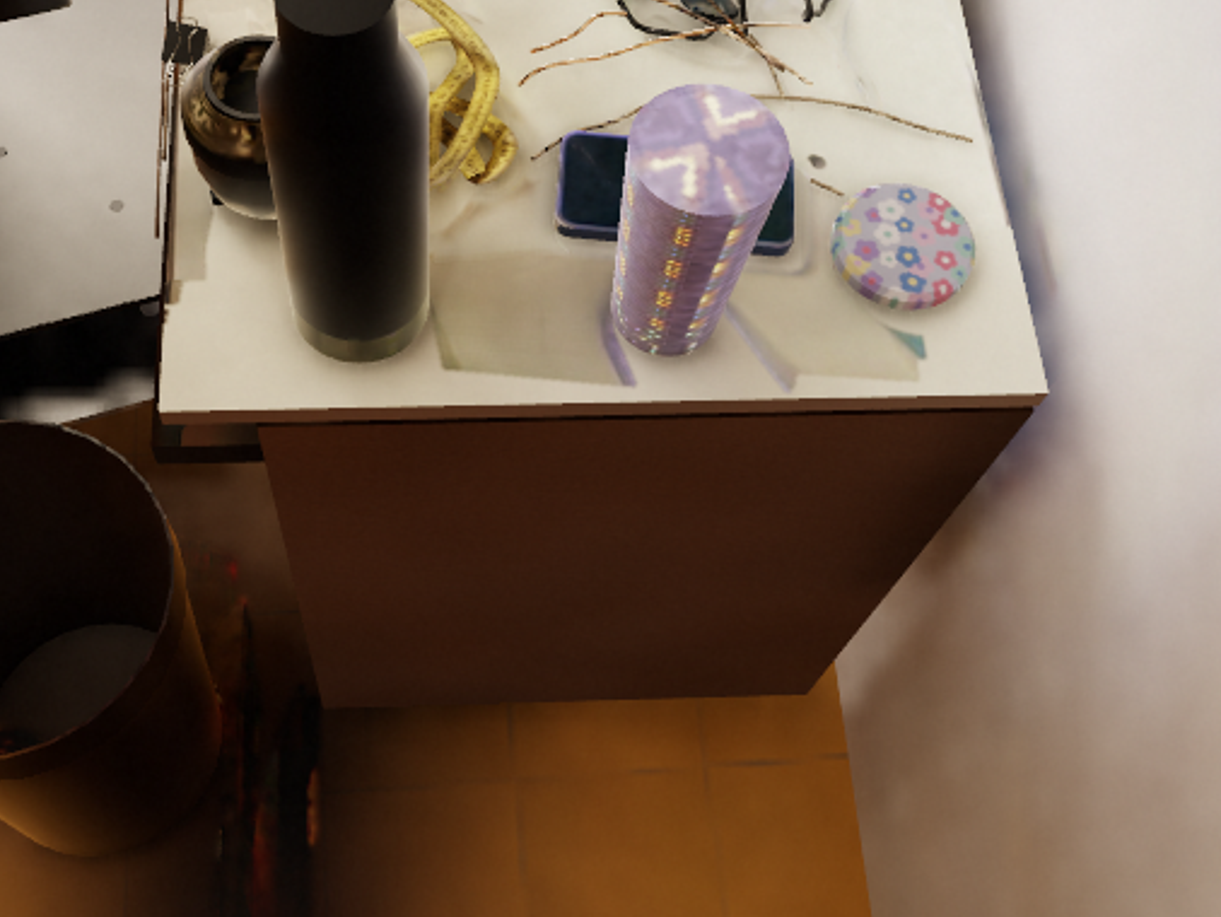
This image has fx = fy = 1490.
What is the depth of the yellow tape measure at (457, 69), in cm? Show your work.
Real span ~ 13.0 cm
Edges: (447, 5), (477, 185)
Span in the image = sqrt((477 - 447)**2 + (185 - 5)**2) = 182 px
Distance from the camera = focal length * real span / span in the image = 1490 * 13.0 / 182 = 106.4 cm
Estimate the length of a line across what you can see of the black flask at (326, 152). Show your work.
Real span ~ 8.7 cm
Edges: (266, 152), (429, 152)
Span in the image = 429 - 266 = 163 px
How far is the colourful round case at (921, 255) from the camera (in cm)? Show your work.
Real span ~ 9.2 cm
Edges: (839, 214), (967, 278)
Span in the image = sqrt((967 - 839)**2 + (278 - 214)**2) = 143 px
Distance from the camera = focal length * real span / span in the image = 1490 * 9.2 / 143 = 95.9 cm
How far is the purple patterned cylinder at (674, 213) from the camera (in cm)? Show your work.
Real span ~ 8.3 cm
Edges: (622, 189), (752, 249)
Span in the image = sqrt((752 - 622)**2 + (249 - 189)**2) = 143 px
Distance from the camera = focal length * real span / span in the image = 1490 * 8.3 / 143 = 86.5 cm
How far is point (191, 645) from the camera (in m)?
1.331
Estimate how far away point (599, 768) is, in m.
1.528
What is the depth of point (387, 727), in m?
1.541
